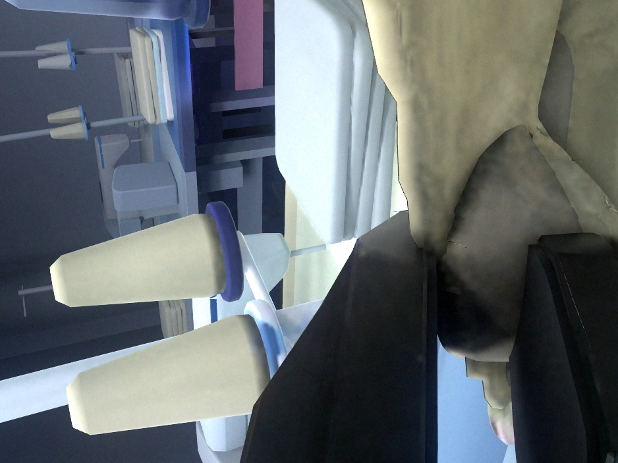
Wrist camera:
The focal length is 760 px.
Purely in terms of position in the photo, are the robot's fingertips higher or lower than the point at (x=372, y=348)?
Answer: Higher
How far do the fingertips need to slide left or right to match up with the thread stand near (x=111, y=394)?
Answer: 19.0 cm to the left
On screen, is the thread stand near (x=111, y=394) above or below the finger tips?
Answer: Below
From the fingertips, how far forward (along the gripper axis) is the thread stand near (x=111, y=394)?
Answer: Approx. 22.7 cm
